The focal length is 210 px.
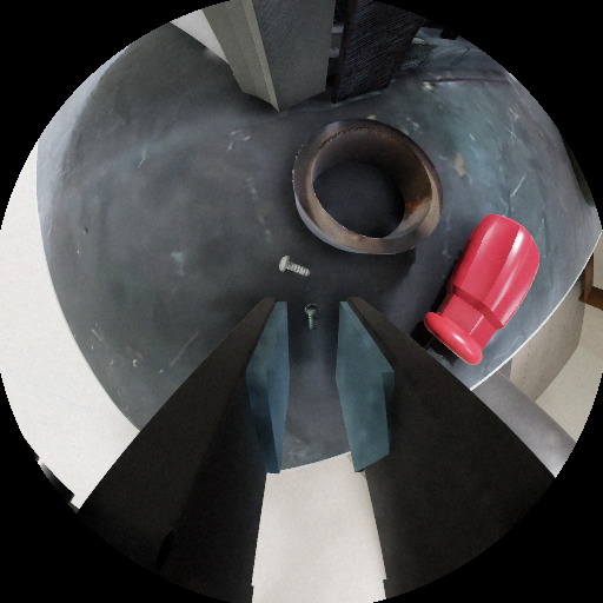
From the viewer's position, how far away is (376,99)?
0.167 feet

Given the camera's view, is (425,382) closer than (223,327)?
Yes

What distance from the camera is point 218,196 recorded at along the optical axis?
6.2 centimetres

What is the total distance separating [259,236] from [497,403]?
0.45 metres

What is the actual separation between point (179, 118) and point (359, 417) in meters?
0.11

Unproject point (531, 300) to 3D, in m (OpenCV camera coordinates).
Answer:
(0.132, 0.000, 0.071)

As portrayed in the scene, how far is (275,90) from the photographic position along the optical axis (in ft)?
0.13

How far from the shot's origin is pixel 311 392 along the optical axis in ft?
0.27

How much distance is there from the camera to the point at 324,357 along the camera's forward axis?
0.08 meters

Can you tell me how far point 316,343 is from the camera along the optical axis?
0.249 feet

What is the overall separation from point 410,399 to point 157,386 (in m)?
0.11

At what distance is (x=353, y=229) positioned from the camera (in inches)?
2.57

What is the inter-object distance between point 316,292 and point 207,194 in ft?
0.17

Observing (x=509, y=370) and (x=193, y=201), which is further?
(x=509, y=370)

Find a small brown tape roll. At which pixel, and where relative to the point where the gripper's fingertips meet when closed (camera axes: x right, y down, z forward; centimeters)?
(355,133), offset (1.0, -5.6, -2.7)

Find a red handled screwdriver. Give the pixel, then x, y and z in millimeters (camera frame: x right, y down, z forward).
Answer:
[484, 266], at (56, -11, 47)

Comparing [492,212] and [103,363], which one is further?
[103,363]

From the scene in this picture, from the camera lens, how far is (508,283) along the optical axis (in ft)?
0.13

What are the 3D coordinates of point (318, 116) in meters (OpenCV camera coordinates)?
(0.006, -0.064, 0.054)
